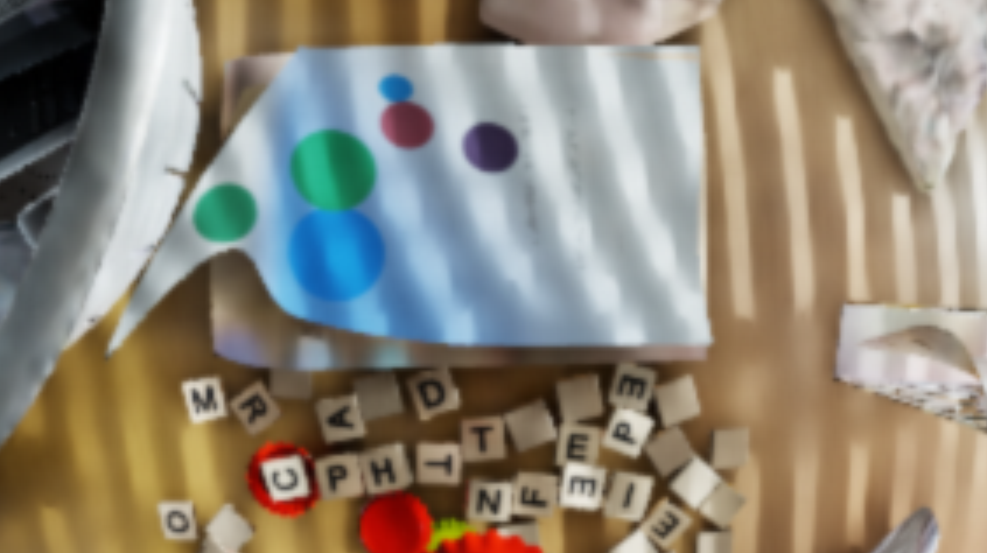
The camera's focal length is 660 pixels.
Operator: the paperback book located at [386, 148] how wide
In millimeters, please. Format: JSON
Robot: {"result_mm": 128}
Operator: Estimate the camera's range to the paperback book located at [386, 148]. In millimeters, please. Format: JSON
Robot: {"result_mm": 249}
